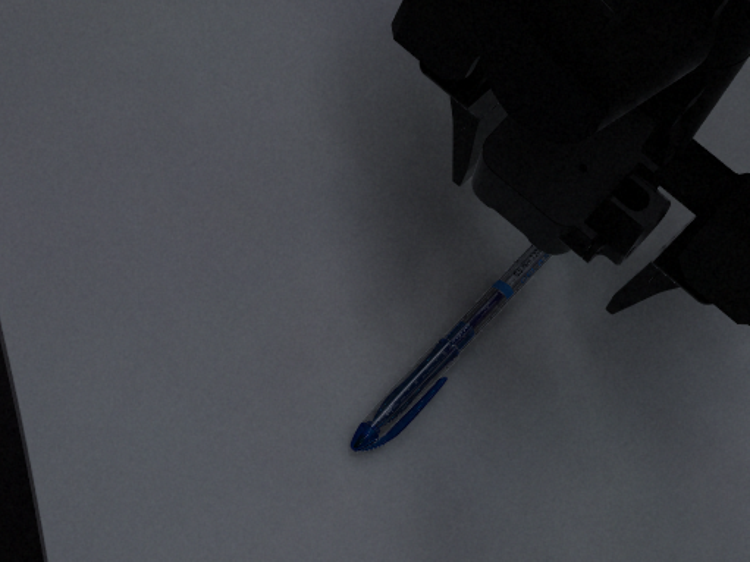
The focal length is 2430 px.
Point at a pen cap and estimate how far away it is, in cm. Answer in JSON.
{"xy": [429, 366], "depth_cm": 102.9}
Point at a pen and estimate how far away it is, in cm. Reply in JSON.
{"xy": [505, 285], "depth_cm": 105.0}
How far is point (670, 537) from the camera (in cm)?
102.5
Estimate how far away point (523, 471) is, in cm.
102.8
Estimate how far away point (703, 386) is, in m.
1.055
